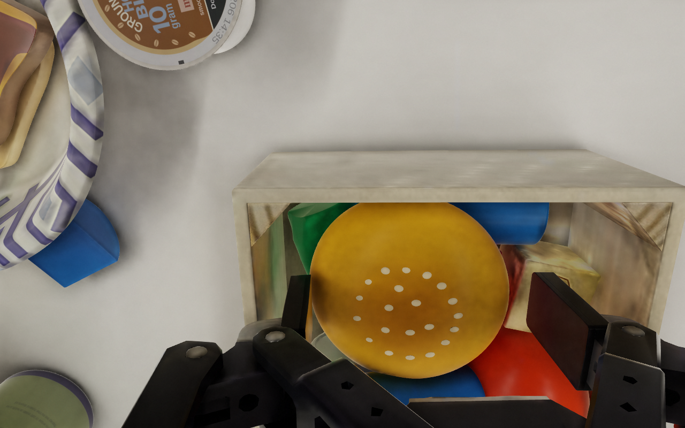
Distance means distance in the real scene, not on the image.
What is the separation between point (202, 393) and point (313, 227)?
7.9 cm

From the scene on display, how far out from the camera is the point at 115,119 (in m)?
0.190

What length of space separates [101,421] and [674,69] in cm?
31.1

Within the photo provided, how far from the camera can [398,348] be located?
0.502 ft

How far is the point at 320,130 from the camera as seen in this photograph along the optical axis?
18.8 cm

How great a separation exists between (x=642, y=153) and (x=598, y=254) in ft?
0.167

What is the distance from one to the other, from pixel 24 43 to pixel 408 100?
0.143 metres

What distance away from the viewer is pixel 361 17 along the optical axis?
0.174 meters

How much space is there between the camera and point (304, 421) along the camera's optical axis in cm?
9.4

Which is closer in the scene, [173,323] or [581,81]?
[581,81]

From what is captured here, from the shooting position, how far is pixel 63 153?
19.0 centimetres

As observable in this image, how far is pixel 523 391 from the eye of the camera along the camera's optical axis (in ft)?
0.540

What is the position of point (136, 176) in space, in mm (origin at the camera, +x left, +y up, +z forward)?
(90, 16, 197)

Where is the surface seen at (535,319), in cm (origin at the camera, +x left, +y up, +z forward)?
(-6.6, -3.6, 15.5)

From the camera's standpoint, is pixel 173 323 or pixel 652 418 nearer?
pixel 652 418

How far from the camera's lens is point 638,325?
118 mm

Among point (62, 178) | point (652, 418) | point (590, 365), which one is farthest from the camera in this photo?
point (62, 178)
